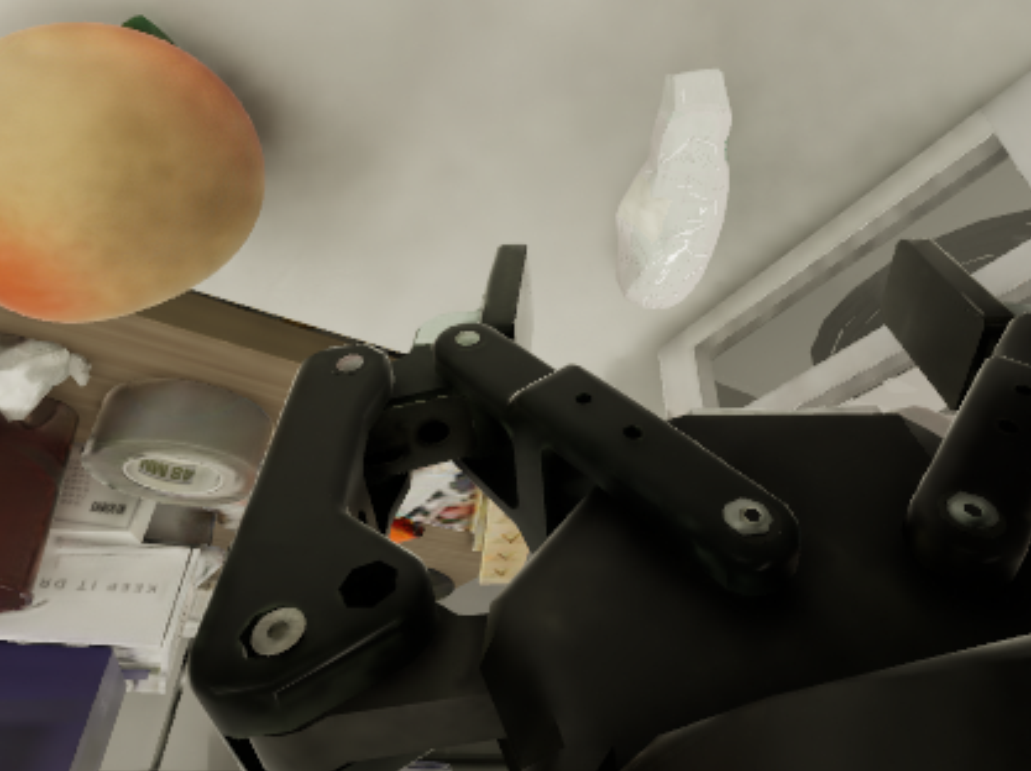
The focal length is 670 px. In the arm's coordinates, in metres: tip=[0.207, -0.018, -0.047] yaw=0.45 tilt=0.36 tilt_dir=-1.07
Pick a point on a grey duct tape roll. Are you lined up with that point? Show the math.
Grey duct tape roll: at (221, 465)
Spot straight below the gripper: (677, 129)
Offset right in the image ~ -0.285 m
Offset up in the image ~ -0.314 m
Image right, in the arm's axes = (cos(yaw), sin(yaw)) = (cos(0.45), sin(0.45)) = (0.900, 0.435)
Image up, in the arm's axes = (-sin(yaw), cos(yaw)) = (-0.435, 0.900)
Move = offset right * image right + offset up * image up = -0.285 * (0.900, 0.435) + (-0.314) * (-0.435, 0.900) = (-0.120, -0.407) m
Goal = tip + move = (0.207, -0.018) + (-0.120, -0.407) = (0.087, -0.425) m
Distance to move = sqrt((-0.120)**2 + (-0.407)**2) = 0.424 m
Lined up (within 0.02 m)? 0.424 >= 0.02, so no
